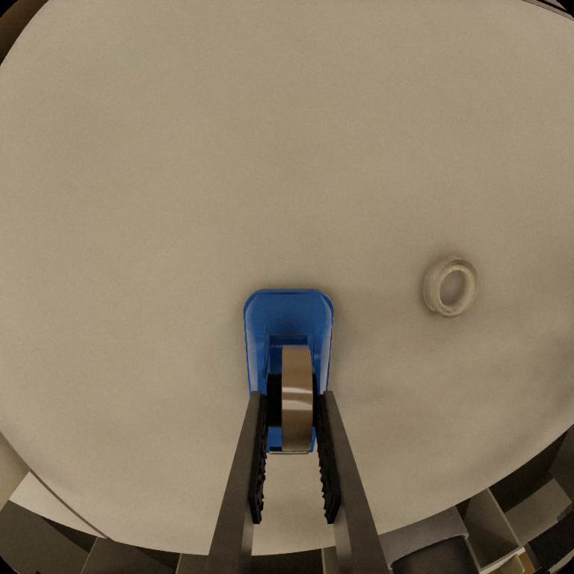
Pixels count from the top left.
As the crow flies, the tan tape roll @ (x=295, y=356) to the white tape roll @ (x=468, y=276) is 0.13 m.
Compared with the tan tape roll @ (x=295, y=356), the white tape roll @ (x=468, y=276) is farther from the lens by 0.04 m.
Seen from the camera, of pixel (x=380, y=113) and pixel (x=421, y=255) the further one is pixel (x=421, y=255).
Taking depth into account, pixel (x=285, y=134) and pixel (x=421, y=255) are 0.11 m apart.
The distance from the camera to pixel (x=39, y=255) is 0.16 m.
